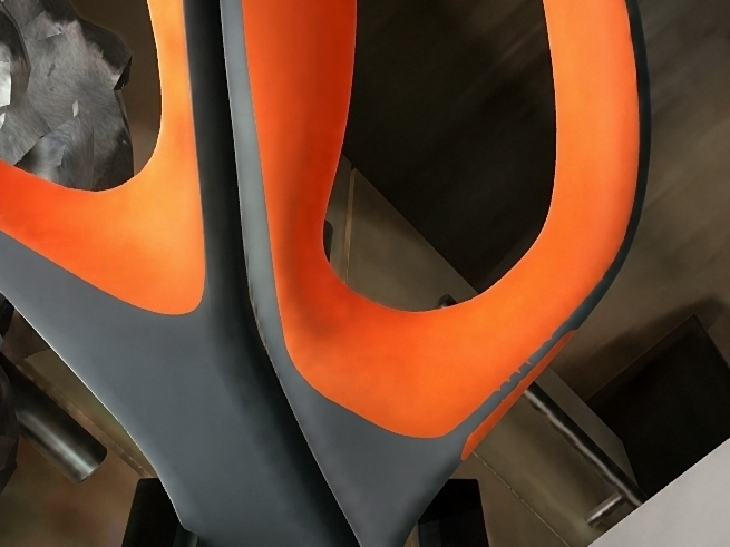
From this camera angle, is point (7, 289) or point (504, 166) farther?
point (504, 166)

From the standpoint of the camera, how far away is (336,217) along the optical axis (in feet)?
2.80

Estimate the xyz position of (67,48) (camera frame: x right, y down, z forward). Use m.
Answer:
(-0.108, -0.082, 0.484)

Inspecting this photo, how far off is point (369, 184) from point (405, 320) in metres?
0.87

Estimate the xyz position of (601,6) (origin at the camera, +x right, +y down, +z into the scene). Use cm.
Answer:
(2.0, -2.3, 11.6)

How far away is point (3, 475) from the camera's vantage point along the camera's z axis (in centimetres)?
33.8

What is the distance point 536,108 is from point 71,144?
0.81 m

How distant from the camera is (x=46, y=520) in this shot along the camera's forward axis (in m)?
0.37

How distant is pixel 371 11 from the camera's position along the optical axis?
1.07 meters

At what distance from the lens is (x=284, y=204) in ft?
0.39

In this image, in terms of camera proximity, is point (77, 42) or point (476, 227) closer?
point (77, 42)

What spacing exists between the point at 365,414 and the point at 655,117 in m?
1.01

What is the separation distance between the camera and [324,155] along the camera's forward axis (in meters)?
0.12

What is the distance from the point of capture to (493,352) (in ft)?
0.42

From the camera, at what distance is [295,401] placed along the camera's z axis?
13.0 centimetres

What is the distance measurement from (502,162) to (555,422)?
0.36 meters

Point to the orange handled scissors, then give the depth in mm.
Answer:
(182,344), 125 mm

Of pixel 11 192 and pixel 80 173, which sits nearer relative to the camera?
pixel 11 192
